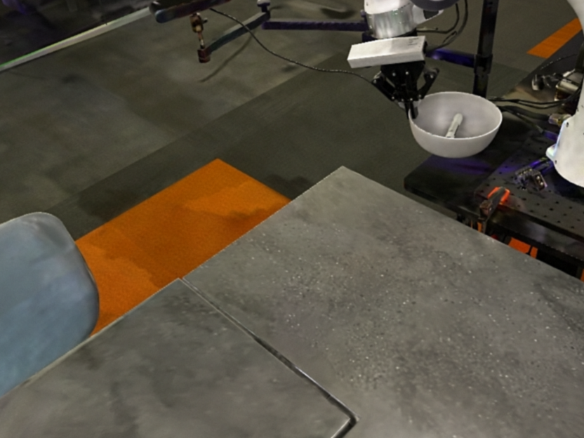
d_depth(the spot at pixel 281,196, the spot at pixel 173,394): 74.1 inches.
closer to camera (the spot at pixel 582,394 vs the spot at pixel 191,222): The spot at pixel 582,394.
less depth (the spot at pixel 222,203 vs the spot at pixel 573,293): The spot at pixel 573,293.
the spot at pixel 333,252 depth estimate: 36.8 inches.
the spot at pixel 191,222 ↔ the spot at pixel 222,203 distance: 6.6 inches.
